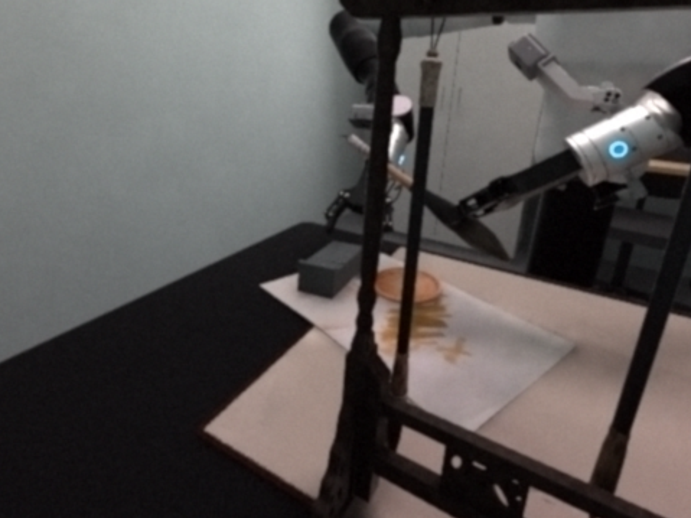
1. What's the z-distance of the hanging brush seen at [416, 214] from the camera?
24 cm
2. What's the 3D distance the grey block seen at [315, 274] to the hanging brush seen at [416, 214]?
35 cm
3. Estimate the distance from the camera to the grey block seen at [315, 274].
58 cm
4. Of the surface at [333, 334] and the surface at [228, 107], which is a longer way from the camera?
The surface at [228, 107]
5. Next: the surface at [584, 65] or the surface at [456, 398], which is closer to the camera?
The surface at [456, 398]
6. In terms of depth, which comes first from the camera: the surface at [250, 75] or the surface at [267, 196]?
The surface at [250, 75]
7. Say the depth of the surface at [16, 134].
119 cm
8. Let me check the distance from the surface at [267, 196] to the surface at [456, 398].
209 cm
